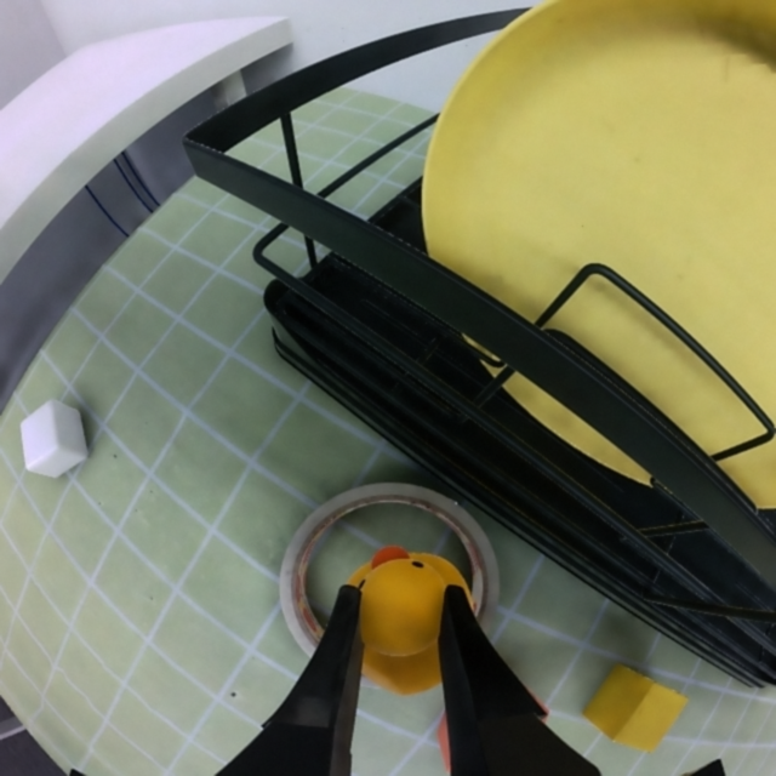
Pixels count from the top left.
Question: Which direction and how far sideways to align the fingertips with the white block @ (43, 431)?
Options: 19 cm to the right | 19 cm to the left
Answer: 19 cm to the left

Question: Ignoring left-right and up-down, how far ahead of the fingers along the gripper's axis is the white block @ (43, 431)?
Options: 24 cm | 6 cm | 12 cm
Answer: 6 cm

